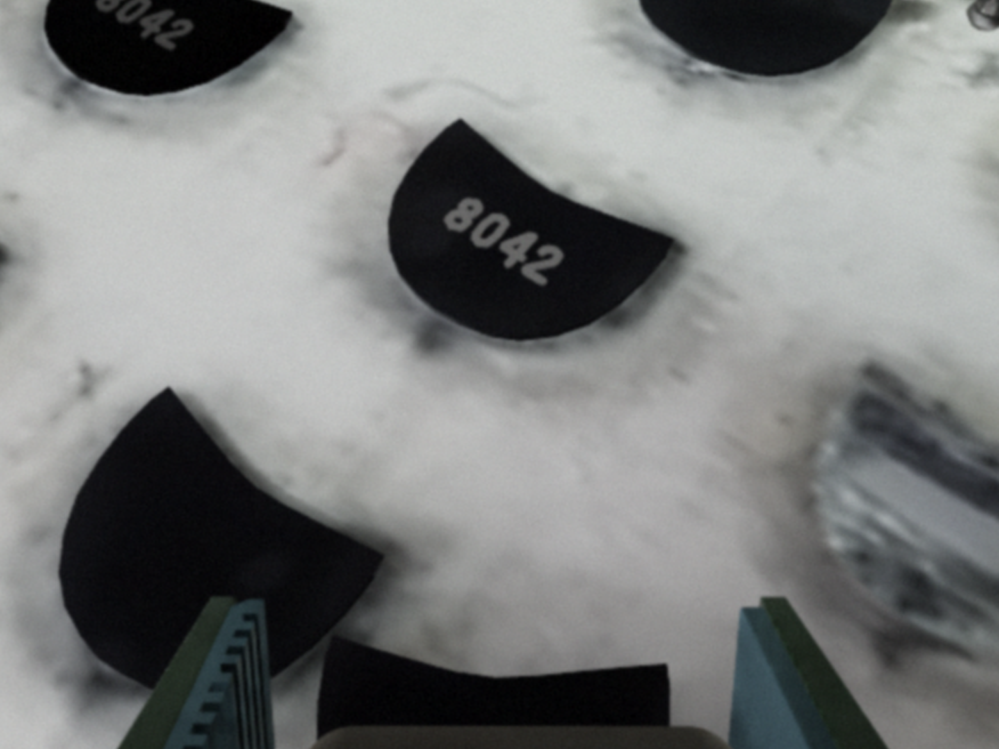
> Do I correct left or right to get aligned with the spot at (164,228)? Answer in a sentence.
Measured against the claw, the spot at (164,228) lies left.
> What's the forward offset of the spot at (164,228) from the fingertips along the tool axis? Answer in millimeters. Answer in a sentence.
In the pointing direction, the distance still to close between the jaws and the spot at (164,228) is 81 mm.
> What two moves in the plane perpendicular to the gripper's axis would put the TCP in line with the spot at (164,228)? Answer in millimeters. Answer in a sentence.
In the tool frame, pointing the fingers straight at the spot at (164,228) calls for a shift of 66 mm left and 51 mm up.
